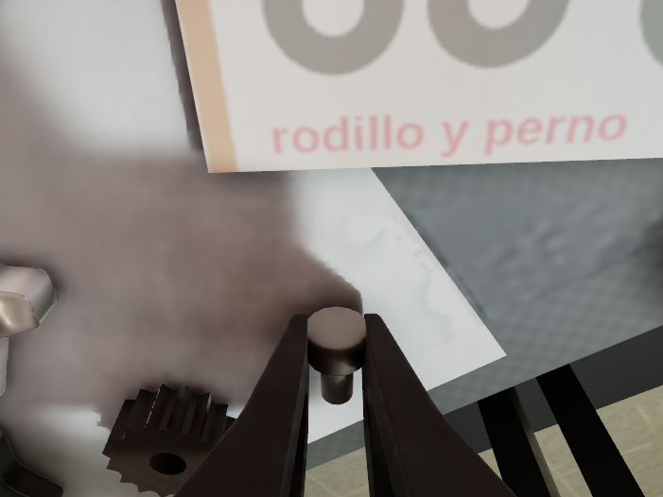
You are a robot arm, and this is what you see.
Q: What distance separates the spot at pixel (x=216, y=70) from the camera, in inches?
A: The depth is 2.9 inches.
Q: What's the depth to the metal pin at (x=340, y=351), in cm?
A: The camera is 9.2 centimeters from the metal pin at (x=340, y=351).
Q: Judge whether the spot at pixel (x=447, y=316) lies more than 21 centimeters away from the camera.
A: no
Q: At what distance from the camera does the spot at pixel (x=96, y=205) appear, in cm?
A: It's about 9.4 centimeters away.
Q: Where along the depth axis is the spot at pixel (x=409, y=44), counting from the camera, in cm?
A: I'd say 7.1 centimeters.
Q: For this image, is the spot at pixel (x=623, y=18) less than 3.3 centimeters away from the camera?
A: no
